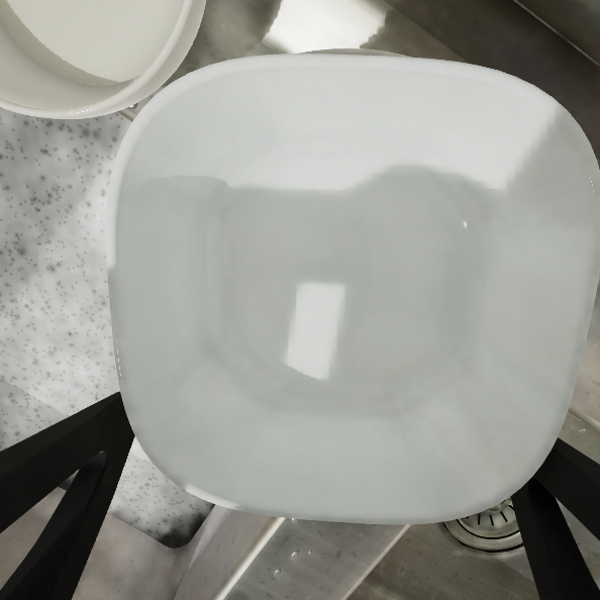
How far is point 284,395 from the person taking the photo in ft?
0.35

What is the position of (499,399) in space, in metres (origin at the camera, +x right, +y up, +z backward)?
(0.044, -0.021, -0.087)

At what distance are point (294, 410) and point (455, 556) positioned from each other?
0.44 metres

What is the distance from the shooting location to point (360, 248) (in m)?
0.10

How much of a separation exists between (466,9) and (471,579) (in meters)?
0.52

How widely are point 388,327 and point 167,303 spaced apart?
5.3cm

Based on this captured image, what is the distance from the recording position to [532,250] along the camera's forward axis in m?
0.08

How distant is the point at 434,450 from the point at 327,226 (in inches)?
2.23

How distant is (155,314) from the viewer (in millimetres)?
84

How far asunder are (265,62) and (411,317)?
66 millimetres

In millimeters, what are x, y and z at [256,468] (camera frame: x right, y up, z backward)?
(-9, -37, -92)

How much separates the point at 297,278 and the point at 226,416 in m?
0.04

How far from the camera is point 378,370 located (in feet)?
0.34

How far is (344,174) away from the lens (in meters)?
0.09

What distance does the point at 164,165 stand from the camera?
0.243 ft

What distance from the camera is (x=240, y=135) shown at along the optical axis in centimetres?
8.0

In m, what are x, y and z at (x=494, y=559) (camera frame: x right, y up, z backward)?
(0.206, -0.270, -0.432)

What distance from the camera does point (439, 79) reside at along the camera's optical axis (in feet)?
0.20
